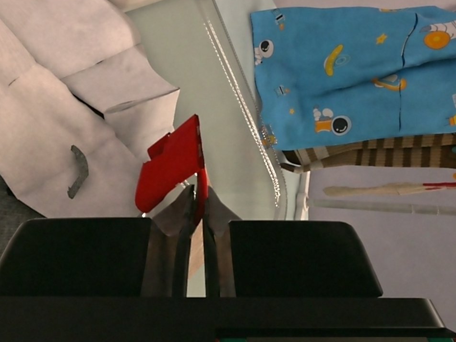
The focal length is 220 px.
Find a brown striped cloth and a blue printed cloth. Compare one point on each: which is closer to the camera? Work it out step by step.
Brown striped cloth: at (437, 159), depth: about 39.0 cm
Blue printed cloth: at (314, 104), depth: about 43.6 cm
Comparison: 39.0 < 43.6
Answer: brown striped cloth
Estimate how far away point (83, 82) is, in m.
0.159
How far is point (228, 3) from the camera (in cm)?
37.7
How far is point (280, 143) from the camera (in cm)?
46.7
